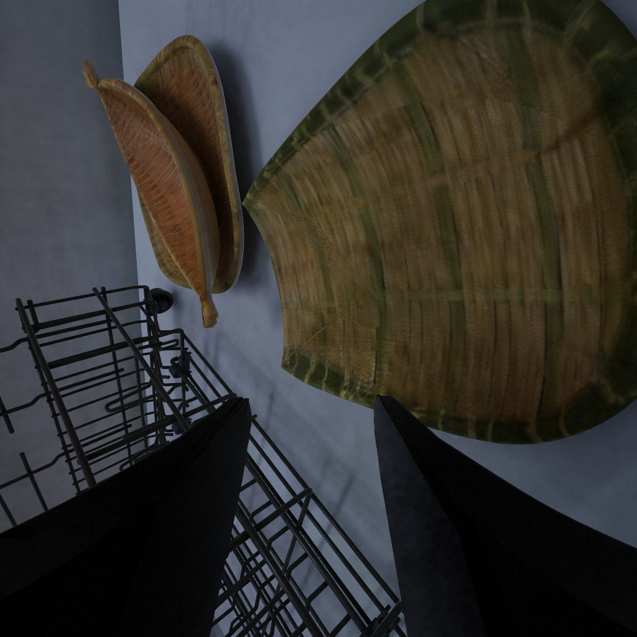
I need to move sideways to line up with the wire dish rack at 161,298, and the move is 206 mm to the left.
The side of the gripper that the orange leaf shaped plate at 137,130 is on is the left.
The remaining forward travel before the fingers are even with the orange leaf shaped plate at 137,130 is 317 mm.
To be in line with pixel 466,157, the fingertips should slide 66 mm to the right.
